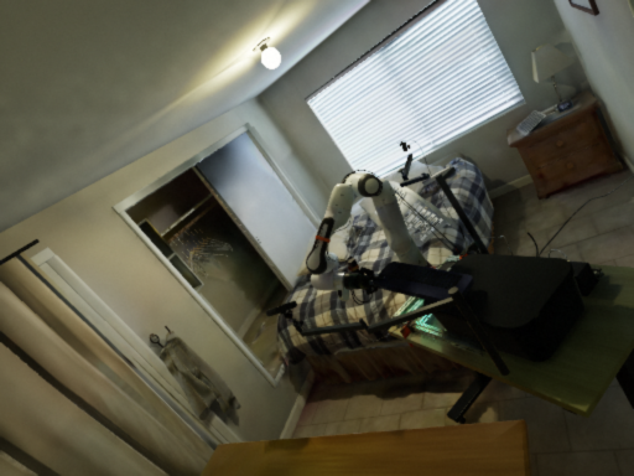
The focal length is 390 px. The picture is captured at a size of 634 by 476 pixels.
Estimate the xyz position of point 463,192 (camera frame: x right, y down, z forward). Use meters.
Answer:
(1.151, -0.354, 3.036)

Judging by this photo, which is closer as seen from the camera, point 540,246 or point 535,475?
point 535,475

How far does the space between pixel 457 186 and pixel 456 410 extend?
1700mm

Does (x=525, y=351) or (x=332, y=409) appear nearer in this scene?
(x=525, y=351)

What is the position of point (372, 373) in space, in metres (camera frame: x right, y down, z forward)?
(0.403, 0.992, 2.832)

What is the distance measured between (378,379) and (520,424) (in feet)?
6.206

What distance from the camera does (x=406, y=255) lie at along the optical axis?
1.902 m

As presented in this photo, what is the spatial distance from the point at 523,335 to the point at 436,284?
35.3 centimetres

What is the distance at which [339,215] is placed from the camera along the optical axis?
1.717 meters

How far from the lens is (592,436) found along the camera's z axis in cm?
171.0

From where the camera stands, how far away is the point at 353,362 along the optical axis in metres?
2.858

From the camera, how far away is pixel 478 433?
3.574ft

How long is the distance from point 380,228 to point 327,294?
81.5cm

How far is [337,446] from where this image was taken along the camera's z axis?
4.473 ft

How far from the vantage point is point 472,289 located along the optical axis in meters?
1.527

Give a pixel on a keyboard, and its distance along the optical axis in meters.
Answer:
(431, 278), 1.551 meters

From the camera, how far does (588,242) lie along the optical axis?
2.689 meters

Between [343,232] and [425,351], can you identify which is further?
[343,232]
